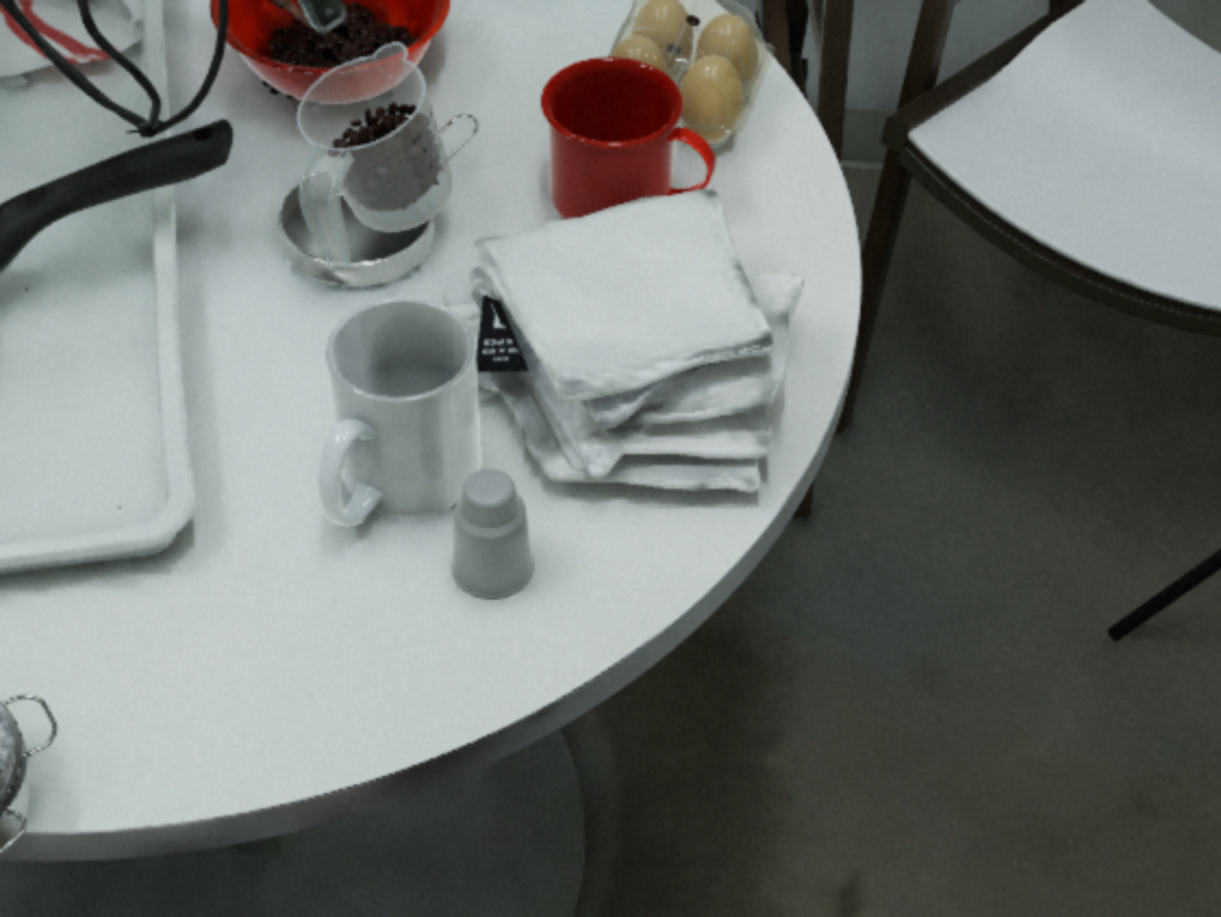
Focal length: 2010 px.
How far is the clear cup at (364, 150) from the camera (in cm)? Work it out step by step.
Actual size: about 10.7 cm
Edge pixels: (330, 70), (399, 230)
Size in pixels = sqrt((399 - 330)^2 + (230 - 70)^2) = 174 px
Depth = focal length * actual size / size in pixels = 2010 * 10.7 / 174 = 123.6 cm
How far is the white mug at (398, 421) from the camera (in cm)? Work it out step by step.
Actual size: about 12.4 cm
Edge pixels: (398, 298), (398, 516)
Size in pixels = 516 - 298 = 218 px
Depth = focal length * actual size / size in pixels = 2010 * 12.4 / 218 = 114.3 cm
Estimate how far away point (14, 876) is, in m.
1.783
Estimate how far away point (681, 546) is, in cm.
115.0
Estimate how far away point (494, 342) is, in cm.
119.2
